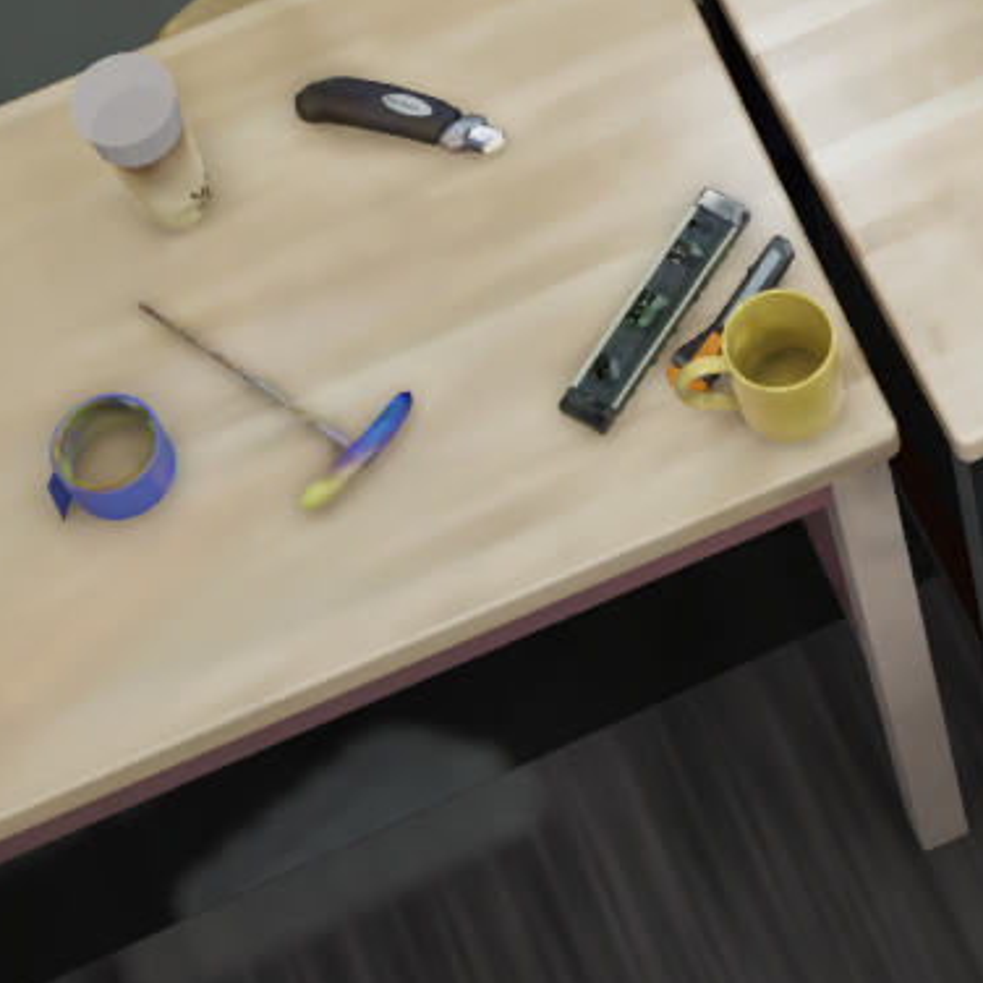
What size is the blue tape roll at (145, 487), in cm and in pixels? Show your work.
True size ≈ 9.8 cm
Edges: (112, 392), (112, 519)
Size in the image = 519 − 392 = 127 px
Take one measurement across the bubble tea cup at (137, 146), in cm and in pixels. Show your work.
True size ≈ 6.7 cm
Edges: (107, 162), (185, 123)
Size in the image = √((185 − 107)² + (162 − 123)²) = 87 px
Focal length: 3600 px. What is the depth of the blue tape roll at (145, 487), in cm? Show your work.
Depth = focal length × true size ÷ size in the image = 3600 × 9.8 ÷ 127 = 277.8 cm
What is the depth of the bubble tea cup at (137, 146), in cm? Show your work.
Depth = focal length × true size ÷ size in the image = 3600 × 6.7 ÷ 87 = 277.2 cm
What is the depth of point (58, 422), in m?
2.831
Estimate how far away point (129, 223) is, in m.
2.909
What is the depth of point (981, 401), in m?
2.755
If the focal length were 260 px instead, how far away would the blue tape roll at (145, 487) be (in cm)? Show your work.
Depth = focal length × true size ÷ size in the image = 260 × 9.8 ÷ 127 = 20.1 cm
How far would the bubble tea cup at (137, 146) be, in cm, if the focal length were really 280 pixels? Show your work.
Depth = focal length × true size ÷ size in the image = 280 × 6.7 ÷ 87 = 21.6 cm
